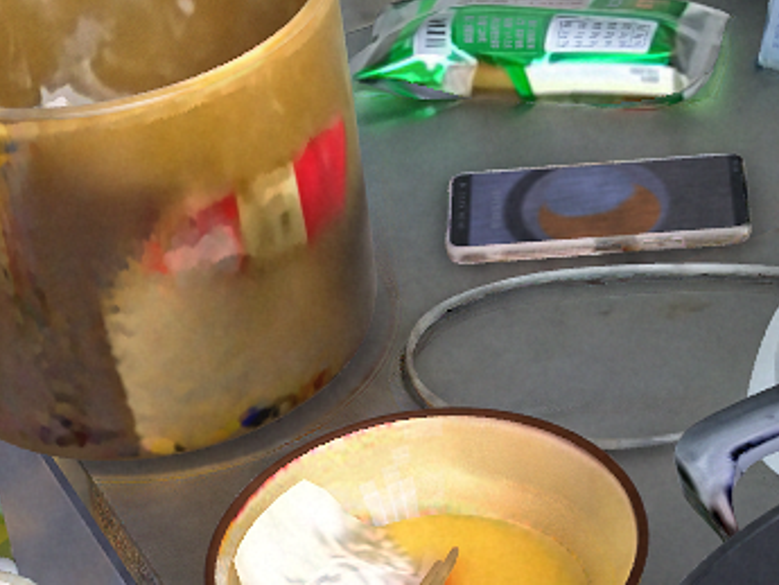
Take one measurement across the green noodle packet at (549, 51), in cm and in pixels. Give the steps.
Actual size ≈ 21.2 cm
Opposite edges: (359, 51), (717, 51)
Apparent size = 717 - 359 = 358 px
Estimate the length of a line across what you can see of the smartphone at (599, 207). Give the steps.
Actual size ≈ 16.4 cm
Opposite edges: (447, 219), (749, 197)
Apparent size = √((749 - 447)² + (219 - 197)²) = 303 px
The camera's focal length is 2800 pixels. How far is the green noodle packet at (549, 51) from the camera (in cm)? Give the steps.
Depth = focal length × actual size / apparent size = 2800 × 21.2 / 358 = 165.8 cm
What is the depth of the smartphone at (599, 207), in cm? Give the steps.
Depth = focal length × actual size / apparent size = 2800 × 16.4 / 303 = 151.6 cm
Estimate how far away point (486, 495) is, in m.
1.26
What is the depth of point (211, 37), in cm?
150.5
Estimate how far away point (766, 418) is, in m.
1.02
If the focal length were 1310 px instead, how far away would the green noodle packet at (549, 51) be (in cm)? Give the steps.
Depth = focal length × actual size / apparent size = 1310 × 21.2 / 358 = 77.6 cm
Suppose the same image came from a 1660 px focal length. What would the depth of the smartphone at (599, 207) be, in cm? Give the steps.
Depth = focal length × actual size / apparent size = 1660 × 16.4 / 303 = 89.8 cm
